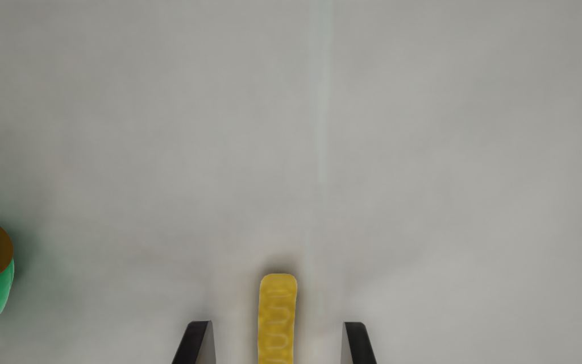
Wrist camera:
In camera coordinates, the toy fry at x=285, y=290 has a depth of 10.3 centimetres.
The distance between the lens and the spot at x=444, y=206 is 10.7 centimetres.
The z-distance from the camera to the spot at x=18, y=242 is 11.0 centimetres.
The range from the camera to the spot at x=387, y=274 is 11.4 centimetres.
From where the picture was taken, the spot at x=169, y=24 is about 9.3 centimetres away.
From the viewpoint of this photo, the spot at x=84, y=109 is 9.9 centimetres away.
